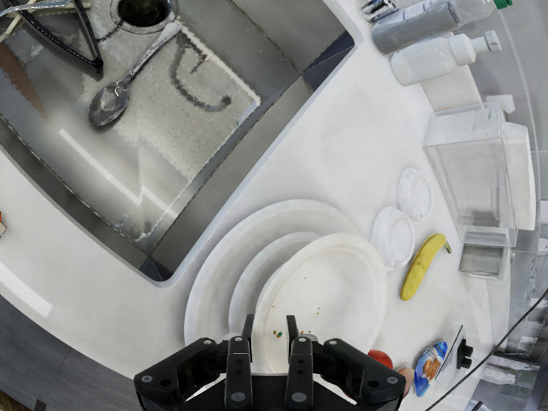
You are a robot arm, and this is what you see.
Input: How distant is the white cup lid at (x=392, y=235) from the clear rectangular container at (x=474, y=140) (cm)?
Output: 20.7
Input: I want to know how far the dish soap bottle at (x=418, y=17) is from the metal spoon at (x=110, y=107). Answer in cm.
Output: 43.5
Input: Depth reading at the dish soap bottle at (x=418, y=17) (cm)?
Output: 25.7
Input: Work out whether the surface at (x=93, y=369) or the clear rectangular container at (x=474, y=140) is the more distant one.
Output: surface at (x=93, y=369)
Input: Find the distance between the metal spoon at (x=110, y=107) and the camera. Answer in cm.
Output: 29.9
